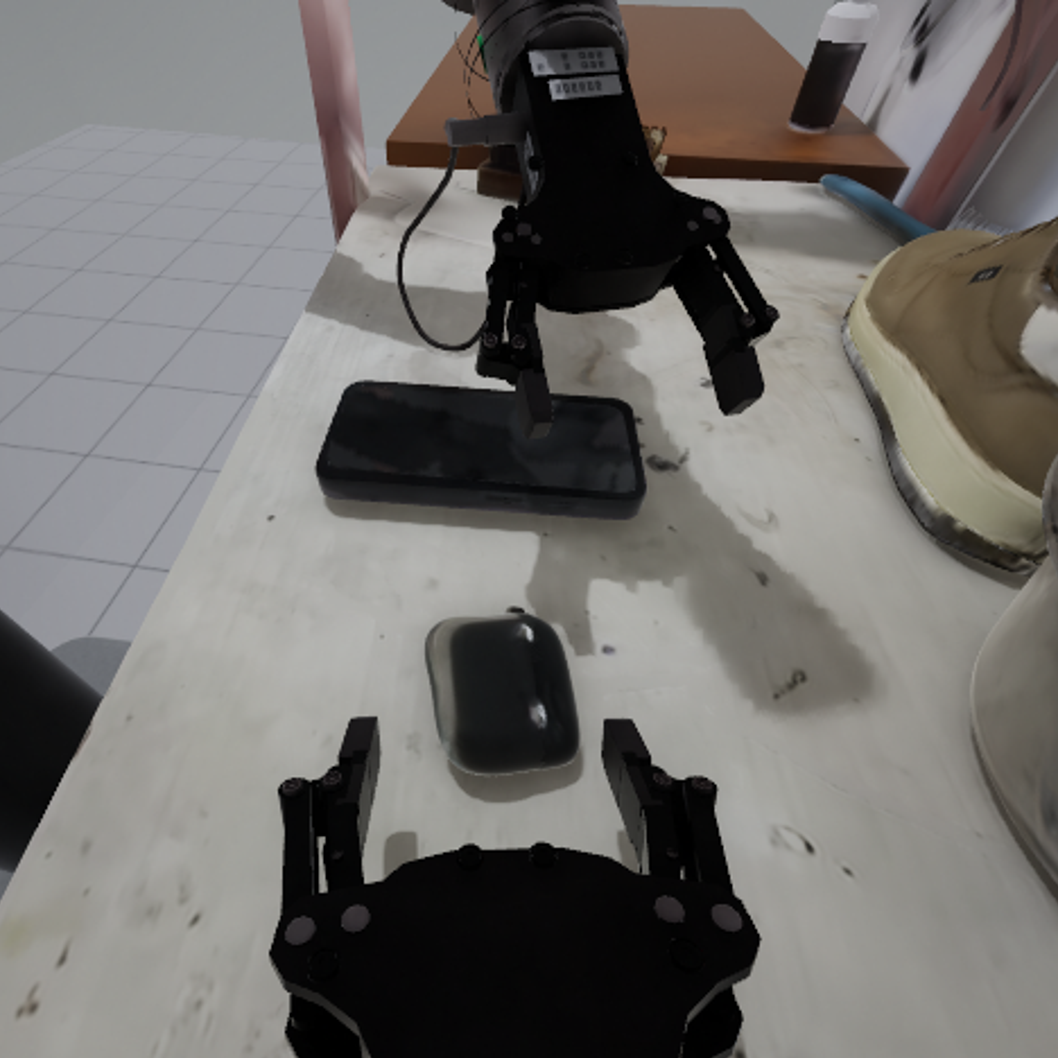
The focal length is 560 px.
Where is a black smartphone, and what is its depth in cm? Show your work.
Pixel: (582, 464)
Edges: (325, 438), (641, 460)
Apparent size = √((641 − 325)² + (460 − 438)²) = 317 px
Real size ≈ 16.1 cm
Distance = focal length × real size ÷ apparent size = 560 × 16.1 ÷ 317 = 28.4 cm
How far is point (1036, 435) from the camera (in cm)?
23.5
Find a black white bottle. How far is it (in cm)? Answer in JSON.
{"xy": [835, 59], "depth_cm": 59.0}
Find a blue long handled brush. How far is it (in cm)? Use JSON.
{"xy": [898, 222], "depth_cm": 48.8}
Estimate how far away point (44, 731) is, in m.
0.354
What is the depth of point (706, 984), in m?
0.095
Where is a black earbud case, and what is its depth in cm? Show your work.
Pixel: (523, 713)
Edges: (489, 614), (515, 772)
Apparent size = √((515 − 489)² + (772 − 614)²) = 160 px
Real size ≈ 5.8 cm
Distance = focal length × real size ÷ apparent size = 560 × 5.8 ÷ 160 = 20.3 cm
